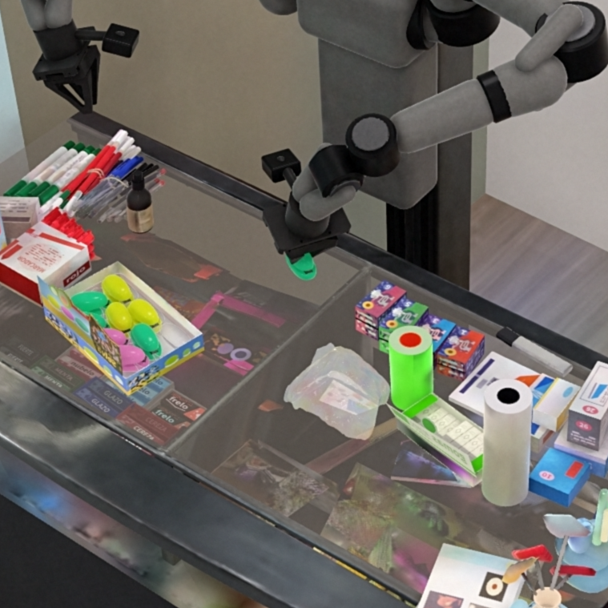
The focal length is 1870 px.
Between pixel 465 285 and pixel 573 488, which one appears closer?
pixel 573 488

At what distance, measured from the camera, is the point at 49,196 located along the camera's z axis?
2.710 m

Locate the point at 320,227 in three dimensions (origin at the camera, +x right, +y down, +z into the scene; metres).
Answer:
(0.022, -0.098, 2.407)

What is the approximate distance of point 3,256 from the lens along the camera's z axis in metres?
2.579

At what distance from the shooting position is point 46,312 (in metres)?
2.534

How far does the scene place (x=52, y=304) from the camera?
2497 mm

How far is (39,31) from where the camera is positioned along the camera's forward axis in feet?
8.279

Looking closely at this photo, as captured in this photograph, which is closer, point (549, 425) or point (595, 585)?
point (595, 585)

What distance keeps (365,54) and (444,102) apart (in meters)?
0.368

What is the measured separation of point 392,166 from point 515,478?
41.7cm

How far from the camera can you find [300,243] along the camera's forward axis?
7.918 feet

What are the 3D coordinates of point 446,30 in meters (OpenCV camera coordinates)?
(0.195, -0.374, 2.562)

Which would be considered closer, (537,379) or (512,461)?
(512,461)

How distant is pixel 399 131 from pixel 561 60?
221mm

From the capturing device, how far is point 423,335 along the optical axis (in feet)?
7.691

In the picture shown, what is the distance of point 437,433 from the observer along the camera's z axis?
234.3cm

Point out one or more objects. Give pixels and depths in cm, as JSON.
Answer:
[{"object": "green oval block", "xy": [149, 344], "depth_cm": 246.1}, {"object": "white roll", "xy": [502, 416], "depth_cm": 216.2}]

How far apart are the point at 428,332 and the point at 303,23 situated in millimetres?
579
